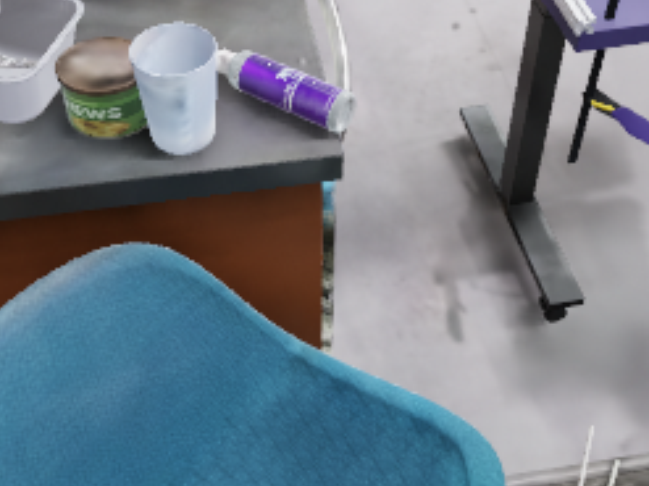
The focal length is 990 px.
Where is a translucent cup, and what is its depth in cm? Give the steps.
Position in the image: (158, 61)
Endpoints: (173, 24), (173, 151)
Apparent size = 151 − 24 = 127 px
Real size ≈ 13.7 cm
Distance = focal length × real size / apparent size = 990 × 13.7 / 127 = 106.8 cm
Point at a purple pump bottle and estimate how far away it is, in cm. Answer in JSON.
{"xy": [300, 98], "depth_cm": 109.2}
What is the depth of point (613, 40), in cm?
138.3
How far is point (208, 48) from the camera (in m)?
1.055
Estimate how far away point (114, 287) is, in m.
1.047
